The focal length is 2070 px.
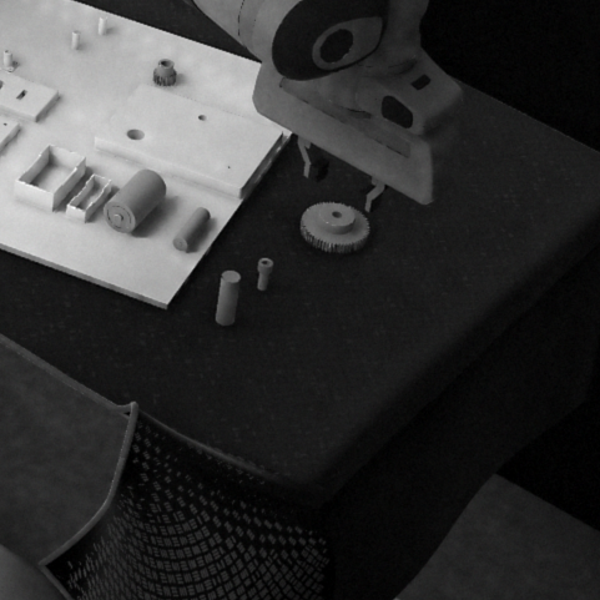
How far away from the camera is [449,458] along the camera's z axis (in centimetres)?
190.7

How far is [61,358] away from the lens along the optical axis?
1.72 meters

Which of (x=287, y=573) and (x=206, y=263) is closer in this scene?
(x=287, y=573)

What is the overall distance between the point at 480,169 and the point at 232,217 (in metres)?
0.27

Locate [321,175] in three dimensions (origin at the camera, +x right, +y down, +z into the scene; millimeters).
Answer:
(19, -113, 1878)

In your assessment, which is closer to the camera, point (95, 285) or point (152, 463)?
point (152, 463)

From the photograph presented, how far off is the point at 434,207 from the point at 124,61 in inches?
13.84

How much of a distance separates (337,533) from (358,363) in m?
0.14

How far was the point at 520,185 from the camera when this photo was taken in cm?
199.0

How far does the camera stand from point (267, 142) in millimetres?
1954

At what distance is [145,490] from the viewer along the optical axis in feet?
5.32

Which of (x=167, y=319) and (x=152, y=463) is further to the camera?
(x=167, y=319)

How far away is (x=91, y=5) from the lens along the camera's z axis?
2.13 meters

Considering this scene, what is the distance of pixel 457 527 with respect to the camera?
9.019 ft

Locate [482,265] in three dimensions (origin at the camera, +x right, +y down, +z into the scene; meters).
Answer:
(0.166, -0.032, 1.890)

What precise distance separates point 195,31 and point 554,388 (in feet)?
1.69

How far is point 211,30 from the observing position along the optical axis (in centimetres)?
212.3
